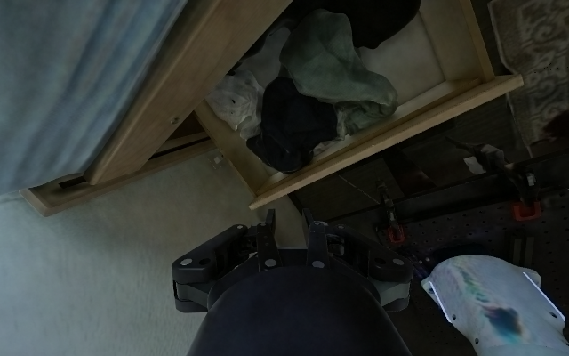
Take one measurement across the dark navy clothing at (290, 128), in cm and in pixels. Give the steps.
Physical size ≈ 21.5 cm
Opposite edges: (267, 165), (311, 96)
Apparent size = √((311 − 267)² + (165 − 96)²) = 82 px
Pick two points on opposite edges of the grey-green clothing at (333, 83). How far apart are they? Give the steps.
Physical size ≈ 28.7 cm
Opposite edges: (301, 21), (359, 131)
Apparent size = √((359 − 301)² + (131 − 21)²) = 124 px
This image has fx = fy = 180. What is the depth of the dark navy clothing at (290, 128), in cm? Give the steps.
Distance from the camera = focal length × physical size ÷ apparent size = 180 × 21.5 ÷ 82 = 47.2 cm
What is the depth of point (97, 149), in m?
0.32
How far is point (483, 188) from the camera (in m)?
0.35
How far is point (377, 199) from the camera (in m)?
1.15
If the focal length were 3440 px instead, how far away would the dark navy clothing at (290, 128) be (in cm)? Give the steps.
Distance from the camera = focal length × physical size ÷ apparent size = 3440 × 21.5 ÷ 82 = 902.0 cm
